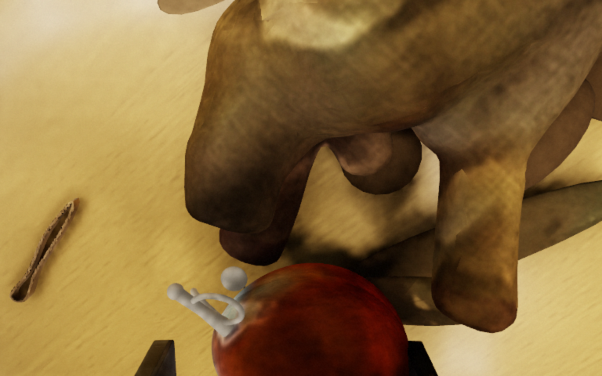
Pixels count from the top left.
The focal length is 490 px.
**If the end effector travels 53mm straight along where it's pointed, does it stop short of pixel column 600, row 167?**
No

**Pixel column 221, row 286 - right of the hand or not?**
No

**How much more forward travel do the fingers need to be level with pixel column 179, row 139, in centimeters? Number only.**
3.2

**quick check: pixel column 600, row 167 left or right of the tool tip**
right

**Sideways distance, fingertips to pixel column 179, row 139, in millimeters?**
47 left

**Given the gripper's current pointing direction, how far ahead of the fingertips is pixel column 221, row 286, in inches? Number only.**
1.3

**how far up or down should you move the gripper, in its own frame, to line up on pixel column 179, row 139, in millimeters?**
78 up

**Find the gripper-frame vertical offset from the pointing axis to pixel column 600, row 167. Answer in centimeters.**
6.7 up

